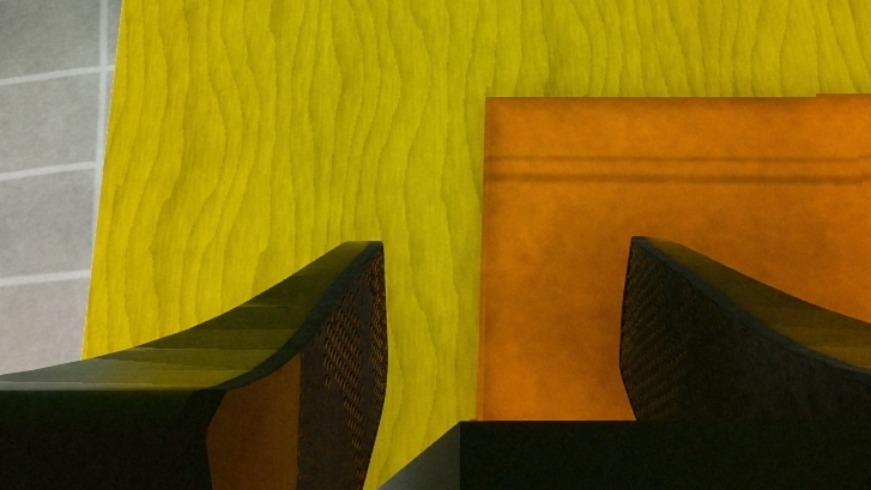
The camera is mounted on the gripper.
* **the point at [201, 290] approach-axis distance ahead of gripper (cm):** 3.0
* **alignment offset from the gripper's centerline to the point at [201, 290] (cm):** left by 5.9 / down by 1.4
